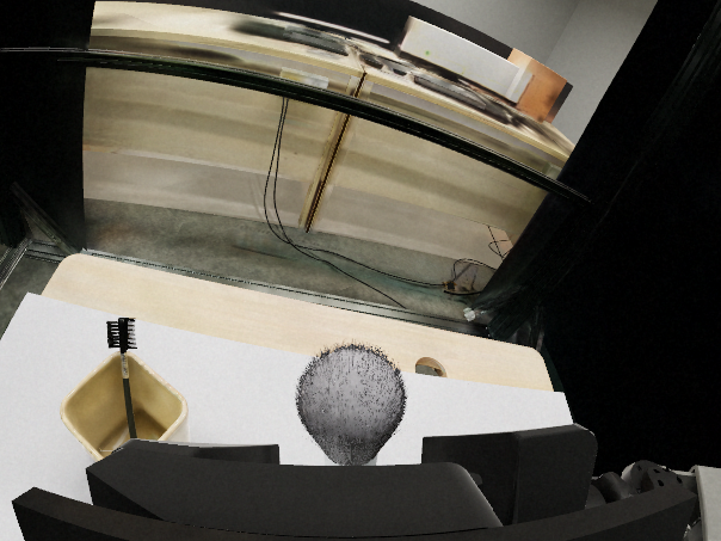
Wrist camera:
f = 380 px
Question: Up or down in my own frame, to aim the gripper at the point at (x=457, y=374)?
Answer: Down.

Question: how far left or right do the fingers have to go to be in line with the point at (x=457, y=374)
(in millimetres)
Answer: Right by 162 mm.

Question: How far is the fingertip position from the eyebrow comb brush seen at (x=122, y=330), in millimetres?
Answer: About 211 mm.

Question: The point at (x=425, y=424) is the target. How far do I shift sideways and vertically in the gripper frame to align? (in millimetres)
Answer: Right by 95 mm, down by 95 mm.

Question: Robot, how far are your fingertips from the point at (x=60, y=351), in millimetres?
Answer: About 375 mm.

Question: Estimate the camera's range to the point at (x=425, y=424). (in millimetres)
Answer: About 441 mm.

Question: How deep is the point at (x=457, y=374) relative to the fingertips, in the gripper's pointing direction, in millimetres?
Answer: About 399 mm.

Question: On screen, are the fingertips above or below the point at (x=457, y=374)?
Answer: Below.

